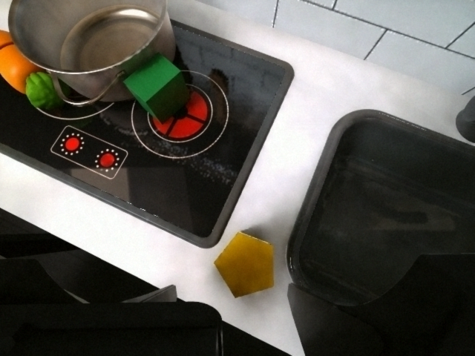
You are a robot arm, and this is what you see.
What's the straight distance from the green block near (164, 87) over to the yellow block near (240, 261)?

14.1 cm

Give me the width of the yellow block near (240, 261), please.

3.7 cm

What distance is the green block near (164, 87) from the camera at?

17.2 cm

